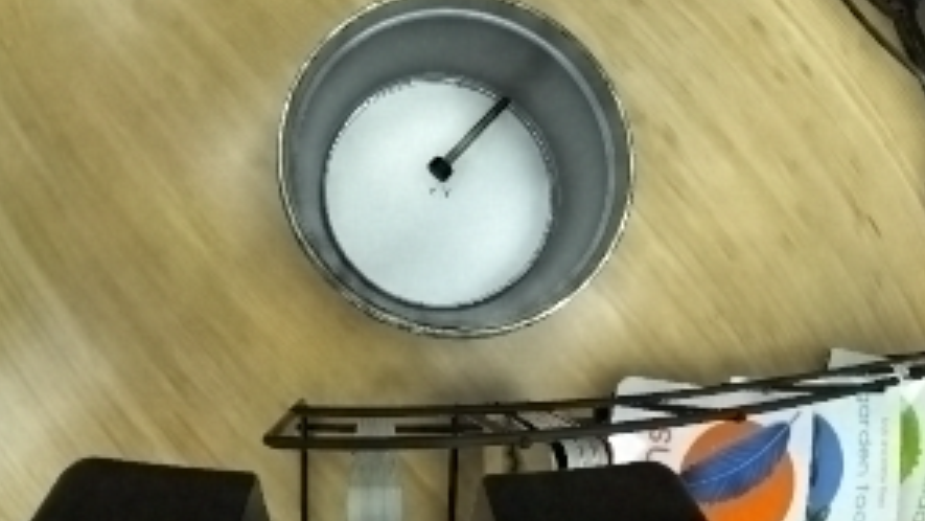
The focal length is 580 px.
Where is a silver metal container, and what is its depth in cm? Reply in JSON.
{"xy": [446, 280], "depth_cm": 22.5}
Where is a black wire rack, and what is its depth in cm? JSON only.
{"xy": [456, 440], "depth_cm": 13.5}
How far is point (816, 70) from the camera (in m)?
0.274
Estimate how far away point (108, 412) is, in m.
0.239
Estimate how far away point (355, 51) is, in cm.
19.4
